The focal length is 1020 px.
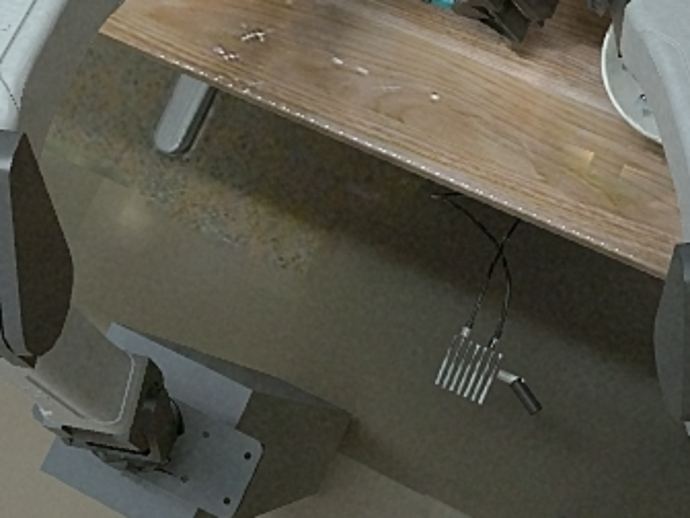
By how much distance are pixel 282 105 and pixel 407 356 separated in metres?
0.888

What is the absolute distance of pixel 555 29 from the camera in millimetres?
893

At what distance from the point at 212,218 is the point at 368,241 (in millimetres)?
281

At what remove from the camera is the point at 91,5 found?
567mm

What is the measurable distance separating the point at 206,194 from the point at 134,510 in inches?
39.66

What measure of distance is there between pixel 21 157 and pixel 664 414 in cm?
140.4

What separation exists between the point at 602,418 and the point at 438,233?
1.296 ft

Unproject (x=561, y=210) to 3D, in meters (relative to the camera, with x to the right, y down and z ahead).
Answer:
(0.180, -0.041, 0.867)

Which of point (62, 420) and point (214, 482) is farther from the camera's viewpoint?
point (214, 482)

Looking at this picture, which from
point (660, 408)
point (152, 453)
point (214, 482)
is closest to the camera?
point (152, 453)

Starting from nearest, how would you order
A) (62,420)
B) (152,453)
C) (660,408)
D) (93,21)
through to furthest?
(93,21), (62,420), (152,453), (660,408)

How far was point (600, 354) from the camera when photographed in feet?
5.572

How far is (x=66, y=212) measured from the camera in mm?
1836

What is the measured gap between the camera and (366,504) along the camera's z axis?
5.567 feet

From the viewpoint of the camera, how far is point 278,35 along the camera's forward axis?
36.21 inches

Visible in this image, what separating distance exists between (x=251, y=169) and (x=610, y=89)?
1.068 metres

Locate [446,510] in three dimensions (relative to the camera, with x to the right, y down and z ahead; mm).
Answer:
(161, 401, 1683)

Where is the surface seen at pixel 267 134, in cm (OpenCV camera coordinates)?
(-13.9, -22.3, 182.0)

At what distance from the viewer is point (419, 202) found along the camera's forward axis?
1.771 m

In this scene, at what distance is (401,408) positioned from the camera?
5.632 ft

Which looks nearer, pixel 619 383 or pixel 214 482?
pixel 214 482

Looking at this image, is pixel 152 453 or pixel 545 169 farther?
pixel 545 169

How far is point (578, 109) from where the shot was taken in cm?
87.9
